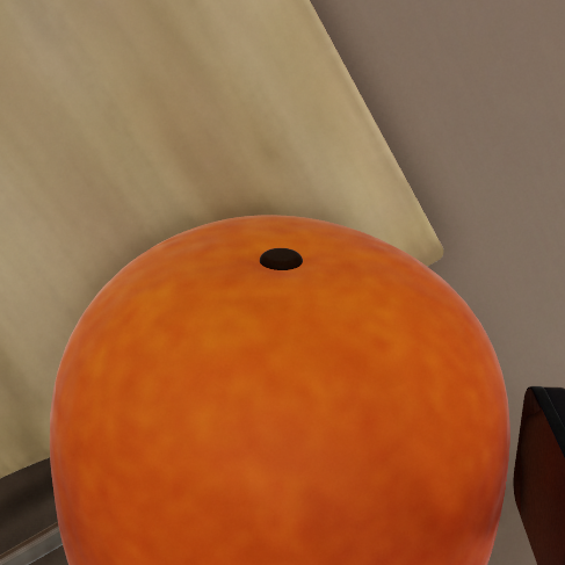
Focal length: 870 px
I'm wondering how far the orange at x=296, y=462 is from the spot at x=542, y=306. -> ~113 millimetres
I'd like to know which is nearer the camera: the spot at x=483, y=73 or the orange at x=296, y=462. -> The orange at x=296, y=462
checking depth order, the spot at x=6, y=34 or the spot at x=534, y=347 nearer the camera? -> The spot at x=6, y=34
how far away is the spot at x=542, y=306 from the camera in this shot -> ~201 millimetres
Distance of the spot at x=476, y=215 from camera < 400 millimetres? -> Yes
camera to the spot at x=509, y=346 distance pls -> ~204 millimetres
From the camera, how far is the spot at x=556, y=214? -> ~191 millimetres
